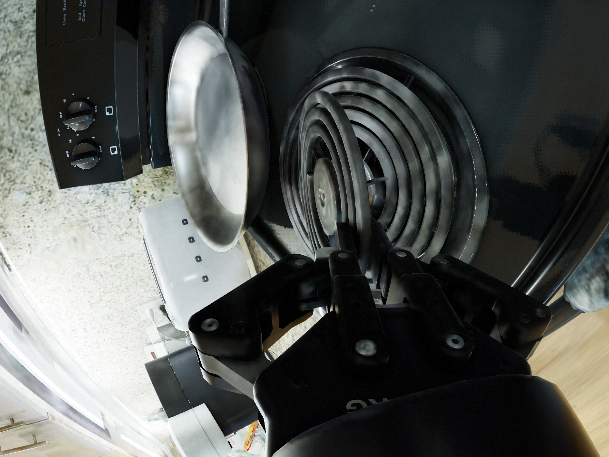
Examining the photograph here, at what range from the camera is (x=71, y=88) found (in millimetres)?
326

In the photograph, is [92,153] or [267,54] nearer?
[267,54]

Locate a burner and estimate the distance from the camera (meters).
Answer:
(329, 198), 0.191 meters

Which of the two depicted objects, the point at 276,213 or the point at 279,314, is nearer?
the point at 279,314

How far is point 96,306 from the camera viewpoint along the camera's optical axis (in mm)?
691

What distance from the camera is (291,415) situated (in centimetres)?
5.8

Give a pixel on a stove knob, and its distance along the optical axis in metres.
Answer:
[82, 114], 0.342 metres

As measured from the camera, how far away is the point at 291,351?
7.8 cm

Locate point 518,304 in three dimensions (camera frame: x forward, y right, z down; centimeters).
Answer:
(8.7, 7.9, 2.8)

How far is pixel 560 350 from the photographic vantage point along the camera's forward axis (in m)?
0.78

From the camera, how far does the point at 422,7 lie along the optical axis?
5.87 inches

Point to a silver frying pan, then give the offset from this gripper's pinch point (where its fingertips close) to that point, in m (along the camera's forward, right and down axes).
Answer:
[200,105], offset (0.266, -0.200, -0.207)

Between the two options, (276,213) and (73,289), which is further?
(73,289)

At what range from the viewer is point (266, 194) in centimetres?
37.5

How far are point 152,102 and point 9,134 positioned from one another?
304 millimetres

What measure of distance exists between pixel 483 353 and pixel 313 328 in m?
0.05

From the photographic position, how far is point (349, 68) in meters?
0.20

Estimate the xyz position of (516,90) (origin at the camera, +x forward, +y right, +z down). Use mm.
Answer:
(125, 121, -79)

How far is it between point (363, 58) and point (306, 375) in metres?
0.22

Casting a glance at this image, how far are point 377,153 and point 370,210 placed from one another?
8.1 cm
